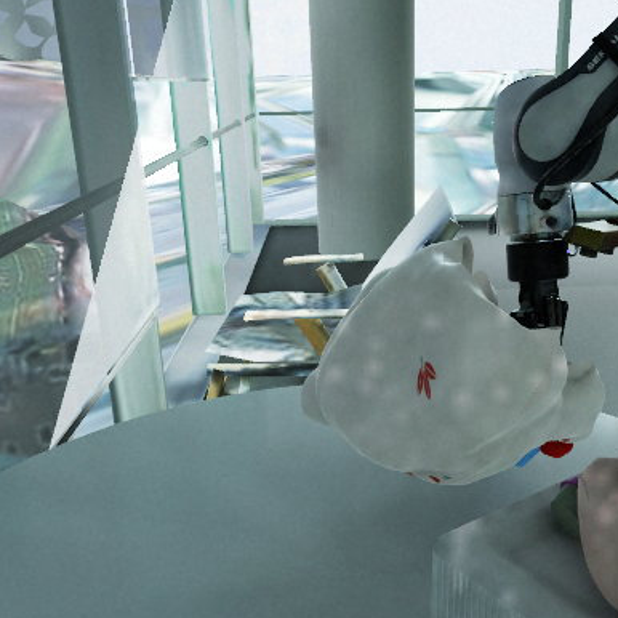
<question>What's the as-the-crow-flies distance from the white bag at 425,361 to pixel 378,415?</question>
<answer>8 cm</answer>
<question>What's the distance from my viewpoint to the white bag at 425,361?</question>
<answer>71 cm</answer>
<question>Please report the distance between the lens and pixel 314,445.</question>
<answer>100 cm</answer>
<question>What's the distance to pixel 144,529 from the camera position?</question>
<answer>83 cm</answer>
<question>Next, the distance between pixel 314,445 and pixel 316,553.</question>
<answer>24 cm</answer>
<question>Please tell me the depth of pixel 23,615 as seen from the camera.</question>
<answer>71 cm</answer>
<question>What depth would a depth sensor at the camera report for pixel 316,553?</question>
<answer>77 cm</answer>
